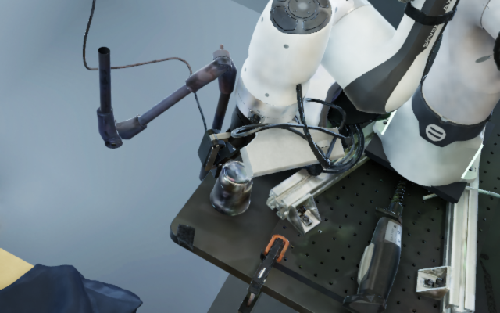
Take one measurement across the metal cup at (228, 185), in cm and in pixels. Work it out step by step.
Physical span ≈ 5.9 cm
Edges: (216, 180), (250, 196)
Span in pixels = √((250 − 216)² + (196 − 180)²) = 38 px
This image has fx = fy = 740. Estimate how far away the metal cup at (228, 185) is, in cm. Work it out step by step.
Distance = focal length × physical span ÷ span in pixels = 740 × 5.9 ÷ 38 = 114.9 cm
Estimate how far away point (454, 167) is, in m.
1.177
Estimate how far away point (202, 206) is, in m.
1.163
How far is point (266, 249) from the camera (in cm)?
110.8
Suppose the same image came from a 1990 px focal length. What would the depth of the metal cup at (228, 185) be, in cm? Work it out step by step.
Distance = focal length × physical span ÷ span in pixels = 1990 × 5.9 ÷ 38 = 309.0 cm
